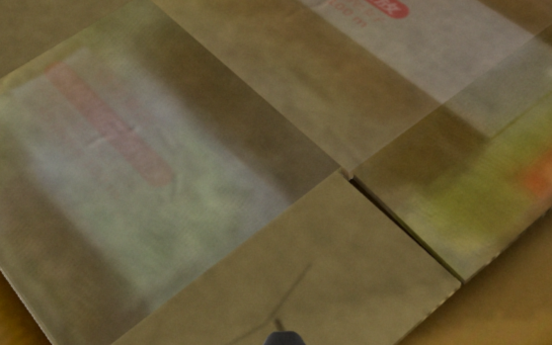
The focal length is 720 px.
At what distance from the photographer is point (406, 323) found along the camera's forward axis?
17.2cm

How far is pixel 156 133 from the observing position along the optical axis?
211 millimetres

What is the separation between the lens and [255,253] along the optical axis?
0.19m

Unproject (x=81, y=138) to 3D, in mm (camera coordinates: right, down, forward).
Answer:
(-57, -10, 213)

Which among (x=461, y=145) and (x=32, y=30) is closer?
(x=461, y=145)

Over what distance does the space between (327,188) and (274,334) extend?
9.2 centimetres

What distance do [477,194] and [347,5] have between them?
84 mm

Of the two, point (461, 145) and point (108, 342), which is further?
point (461, 145)

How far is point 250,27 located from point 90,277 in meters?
0.10

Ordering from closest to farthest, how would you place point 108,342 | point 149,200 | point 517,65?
point 108,342, point 149,200, point 517,65

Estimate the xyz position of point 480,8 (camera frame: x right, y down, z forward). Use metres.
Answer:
(0.068, -0.054, 0.236)

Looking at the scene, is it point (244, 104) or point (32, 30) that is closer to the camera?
point (244, 104)

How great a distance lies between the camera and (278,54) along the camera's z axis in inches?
8.92

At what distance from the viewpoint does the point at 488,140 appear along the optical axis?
0.20 m

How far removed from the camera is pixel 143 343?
6.89 inches

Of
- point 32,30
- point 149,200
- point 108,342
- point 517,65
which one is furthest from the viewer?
point 32,30

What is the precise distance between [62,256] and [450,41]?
0.13m

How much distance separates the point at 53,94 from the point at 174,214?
6.1 cm

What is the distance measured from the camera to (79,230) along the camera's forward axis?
0.639 ft

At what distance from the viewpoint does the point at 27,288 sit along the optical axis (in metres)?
0.19

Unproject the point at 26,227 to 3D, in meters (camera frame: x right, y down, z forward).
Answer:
(-0.068, 0.015, 0.197)

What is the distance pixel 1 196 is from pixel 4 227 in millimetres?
11

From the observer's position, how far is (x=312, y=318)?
175 millimetres
